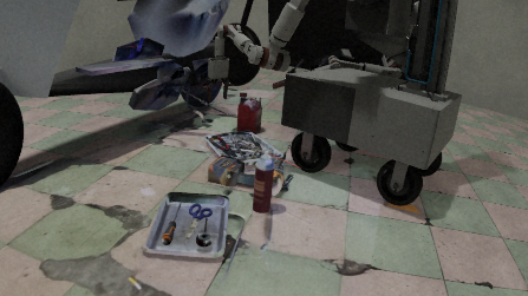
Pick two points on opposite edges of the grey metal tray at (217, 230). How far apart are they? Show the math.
Actual size ≈ 21.5 cm
Opposite edges: (152, 221), (226, 227)
Apparent size = sqrt((226 - 152)^2 + (227 - 221)^2) = 74 px
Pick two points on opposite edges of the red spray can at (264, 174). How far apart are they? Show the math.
Actual size ≈ 19.9 cm
Opposite edges: (261, 213), (266, 150)
Apparent size = sqrt((266 - 261)^2 + (213 - 150)^2) = 63 px
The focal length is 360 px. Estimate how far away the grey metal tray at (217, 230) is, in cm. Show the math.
Distance from the camera = focal length * actual size / apparent size = 360 * 21.5 / 74 = 104.6 cm
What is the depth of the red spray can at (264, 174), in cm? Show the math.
Distance from the camera = focal length * actual size / apparent size = 360 * 19.9 / 63 = 113.7 cm
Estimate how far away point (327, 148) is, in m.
1.343
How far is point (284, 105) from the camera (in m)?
1.306
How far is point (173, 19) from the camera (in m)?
1.575
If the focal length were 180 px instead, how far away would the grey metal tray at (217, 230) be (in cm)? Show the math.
Distance from the camera = focal length * actual size / apparent size = 180 * 21.5 / 74 = 52.3 cm
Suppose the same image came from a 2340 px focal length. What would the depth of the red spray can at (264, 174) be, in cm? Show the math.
Distance from the camera = focal length * actual size / apparent size = 2340 * 19.9 / 63 = 739.1 cm
